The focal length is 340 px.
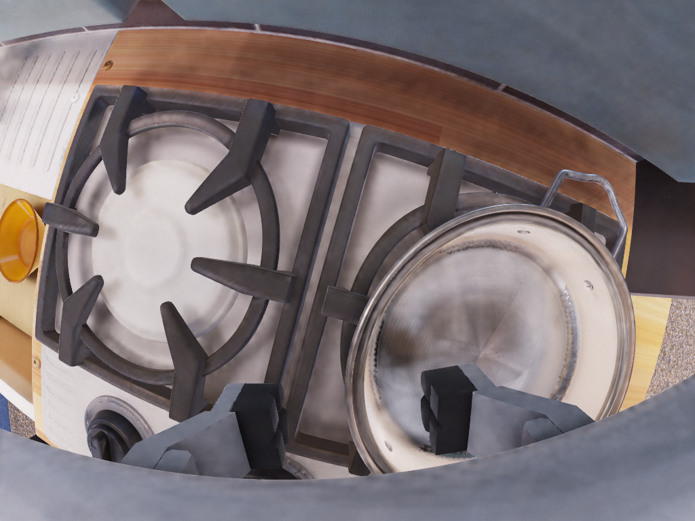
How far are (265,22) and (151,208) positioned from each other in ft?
0.29

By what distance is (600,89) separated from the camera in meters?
0.07

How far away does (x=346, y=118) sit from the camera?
0.481ft

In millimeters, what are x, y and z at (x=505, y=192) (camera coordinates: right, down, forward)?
(67, -29, 131)

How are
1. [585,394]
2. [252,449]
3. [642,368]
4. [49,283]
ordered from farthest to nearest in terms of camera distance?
[642,368] > [49,283] > [585,394] > [252,449]

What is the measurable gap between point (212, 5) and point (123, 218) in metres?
0.10

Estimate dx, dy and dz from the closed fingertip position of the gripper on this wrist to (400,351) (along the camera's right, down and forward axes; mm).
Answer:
(17, -7, 24)

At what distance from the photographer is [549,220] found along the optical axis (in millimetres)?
87

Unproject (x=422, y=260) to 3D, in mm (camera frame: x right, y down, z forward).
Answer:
(20, 0, 87)

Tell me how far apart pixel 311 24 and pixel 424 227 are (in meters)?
0.08

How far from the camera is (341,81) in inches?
5.77

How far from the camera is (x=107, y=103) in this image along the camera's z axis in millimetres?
131

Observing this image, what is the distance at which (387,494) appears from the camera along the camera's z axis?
0.107 ft

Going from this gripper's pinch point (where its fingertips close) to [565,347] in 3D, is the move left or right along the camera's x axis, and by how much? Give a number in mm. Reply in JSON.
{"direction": "right", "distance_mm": 85}

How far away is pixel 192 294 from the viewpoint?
0.13 m

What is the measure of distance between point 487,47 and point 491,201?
0.06 m

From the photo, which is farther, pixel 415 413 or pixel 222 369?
pixel 222 369

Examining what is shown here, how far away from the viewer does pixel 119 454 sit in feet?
0.38

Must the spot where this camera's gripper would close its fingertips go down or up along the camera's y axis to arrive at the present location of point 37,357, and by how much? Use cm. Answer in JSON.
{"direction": "down", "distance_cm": 2.2}

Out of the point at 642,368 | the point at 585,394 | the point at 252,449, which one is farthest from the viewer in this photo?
the point at 642,368

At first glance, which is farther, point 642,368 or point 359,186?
point 642,368

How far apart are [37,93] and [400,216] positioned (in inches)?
9.98

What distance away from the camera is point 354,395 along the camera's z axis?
8.6cm

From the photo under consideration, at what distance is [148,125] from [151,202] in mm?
34

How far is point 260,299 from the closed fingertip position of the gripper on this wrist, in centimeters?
5.1

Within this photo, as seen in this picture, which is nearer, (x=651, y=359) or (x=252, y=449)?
(x=252, y=449)

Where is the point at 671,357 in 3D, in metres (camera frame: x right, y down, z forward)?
(1.011, 0.302, 0.688)
